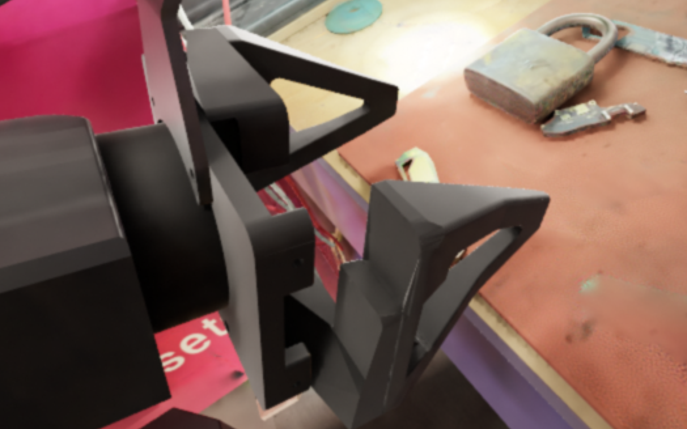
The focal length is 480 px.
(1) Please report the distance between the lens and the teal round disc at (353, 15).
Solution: 33 cm
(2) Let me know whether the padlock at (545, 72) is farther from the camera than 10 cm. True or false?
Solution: True
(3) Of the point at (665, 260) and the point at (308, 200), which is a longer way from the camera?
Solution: The point at (308, 200)
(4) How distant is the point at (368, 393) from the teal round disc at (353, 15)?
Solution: 28 cm
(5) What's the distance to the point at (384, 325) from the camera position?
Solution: 10 cm
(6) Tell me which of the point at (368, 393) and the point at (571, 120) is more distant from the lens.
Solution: The point at (571, 120)
